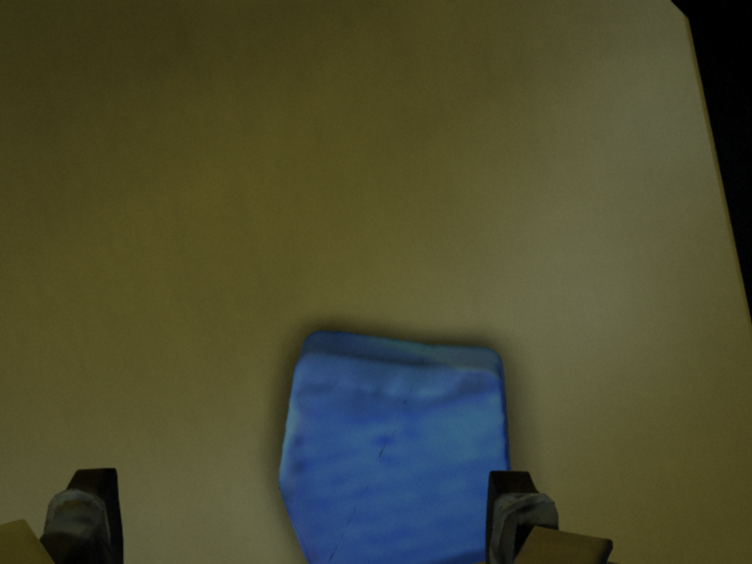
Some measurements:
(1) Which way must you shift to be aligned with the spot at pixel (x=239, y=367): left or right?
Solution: The answer is left.
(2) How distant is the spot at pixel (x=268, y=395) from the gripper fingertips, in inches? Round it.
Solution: Around 3in, I'd say.
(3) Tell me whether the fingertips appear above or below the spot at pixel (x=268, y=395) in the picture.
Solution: In the picture, the fingertips are below the spot at pixel (x=268, y=395).
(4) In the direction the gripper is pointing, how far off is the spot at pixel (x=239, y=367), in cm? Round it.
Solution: Approximately 9cm.
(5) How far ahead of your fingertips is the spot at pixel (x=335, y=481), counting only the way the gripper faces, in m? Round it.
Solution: 0.08m more.
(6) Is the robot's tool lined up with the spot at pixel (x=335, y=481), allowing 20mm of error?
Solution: No.
